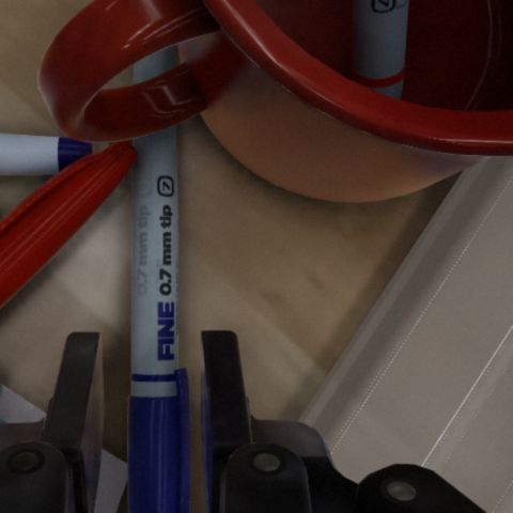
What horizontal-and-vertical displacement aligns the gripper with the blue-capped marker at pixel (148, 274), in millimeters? To line the gripper up with the blue-capped marker at pixel (148, 274), it should move 1 millimetre to the left and 15 millimetres up.
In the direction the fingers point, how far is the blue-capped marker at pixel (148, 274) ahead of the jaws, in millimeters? The gripper's remaining advance to be level with the blue-capped marker at pixel (148, 274) is 16 millimetres.
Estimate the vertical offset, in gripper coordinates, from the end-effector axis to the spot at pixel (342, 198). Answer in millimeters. For the arm to point straight at the spot at pixel (342, 198), its up/down shift in the gripper's own frame is 30 millimetres up.
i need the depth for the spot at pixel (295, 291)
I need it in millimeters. The camera is separated from the spot at pixel (295, 291) by 176 millimetres.
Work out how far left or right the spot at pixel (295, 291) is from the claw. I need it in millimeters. Laterally, the spot at pixel (295, 291) lies away from the gripper tips by 33 millimetres to the right.
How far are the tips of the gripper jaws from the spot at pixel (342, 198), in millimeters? Distance from the fingertips to the spot at pixel (342, 198): 56 millimetres.
